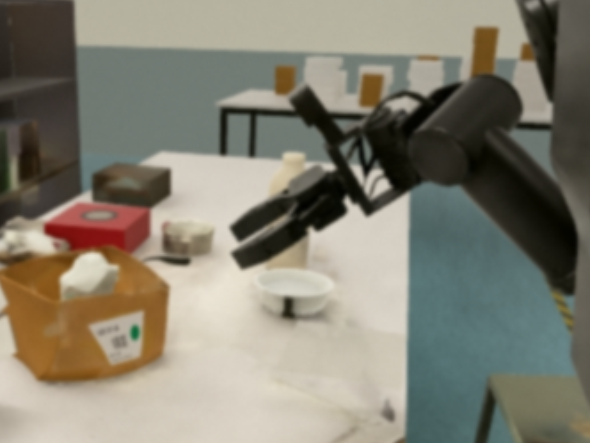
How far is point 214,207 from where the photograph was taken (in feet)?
7.662

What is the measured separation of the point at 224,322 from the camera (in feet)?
4.757

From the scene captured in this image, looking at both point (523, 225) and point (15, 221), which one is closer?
point (523, 225)

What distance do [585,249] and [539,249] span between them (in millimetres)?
274

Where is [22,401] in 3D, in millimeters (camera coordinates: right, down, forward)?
(-419, 276, 1100)

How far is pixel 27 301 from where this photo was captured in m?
1.158

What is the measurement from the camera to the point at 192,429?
1.059 metres

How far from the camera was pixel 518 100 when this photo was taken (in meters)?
0.877

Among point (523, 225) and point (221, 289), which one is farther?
point (221, 289)

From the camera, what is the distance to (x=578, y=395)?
1.539 meters

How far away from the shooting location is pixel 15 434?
3.303 feet

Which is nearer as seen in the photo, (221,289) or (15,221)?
(221,289)

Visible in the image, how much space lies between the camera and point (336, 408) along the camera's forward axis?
3.781ft

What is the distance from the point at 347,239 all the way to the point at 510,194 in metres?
1.233

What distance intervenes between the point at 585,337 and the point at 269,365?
30.37 inches

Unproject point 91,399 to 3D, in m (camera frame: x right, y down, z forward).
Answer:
(-0.315, 0.276, 1.121)

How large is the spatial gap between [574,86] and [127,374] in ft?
2.933
